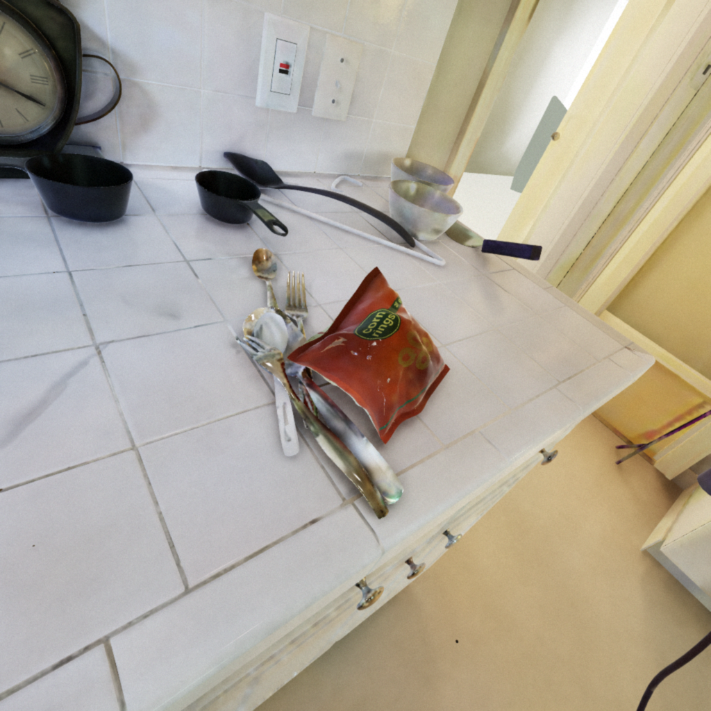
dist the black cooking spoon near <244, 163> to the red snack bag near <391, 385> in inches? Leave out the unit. 20.7
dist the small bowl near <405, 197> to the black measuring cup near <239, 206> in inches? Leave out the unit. 13.5
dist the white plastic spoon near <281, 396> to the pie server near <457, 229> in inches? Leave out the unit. 23.1
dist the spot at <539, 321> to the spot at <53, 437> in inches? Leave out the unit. 23.0
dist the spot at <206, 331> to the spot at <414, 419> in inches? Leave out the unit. 8.4
